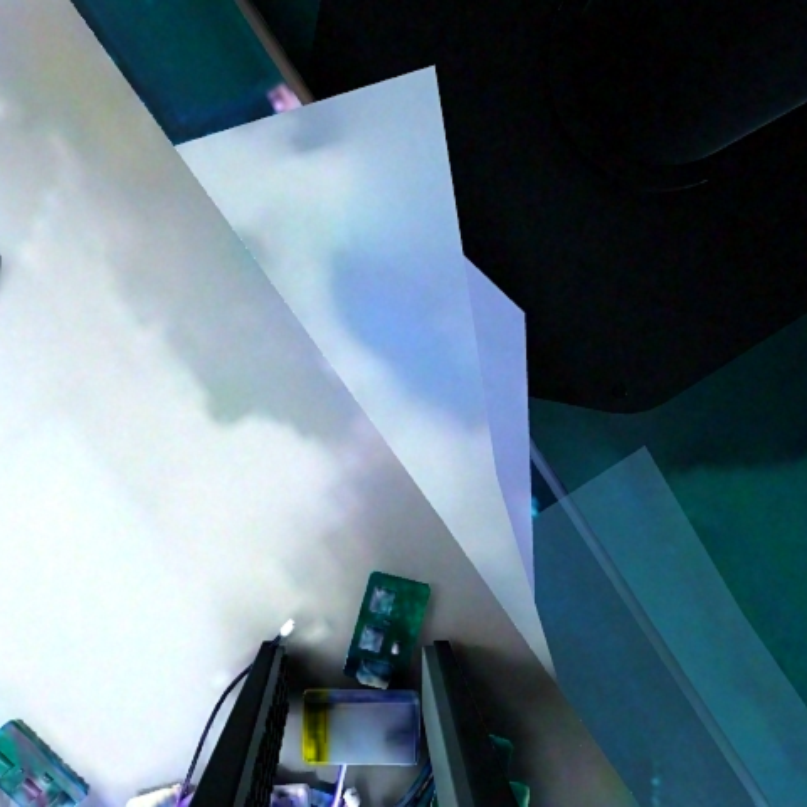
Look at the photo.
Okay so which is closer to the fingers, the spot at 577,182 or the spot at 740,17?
the spot at 740,17
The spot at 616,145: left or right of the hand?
right
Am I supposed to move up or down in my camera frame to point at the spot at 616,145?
up
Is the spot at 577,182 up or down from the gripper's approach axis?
up
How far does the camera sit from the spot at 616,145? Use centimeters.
38 centimeters
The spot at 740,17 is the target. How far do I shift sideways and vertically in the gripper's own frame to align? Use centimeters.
19 centimeters to the right; 26 centimeters up
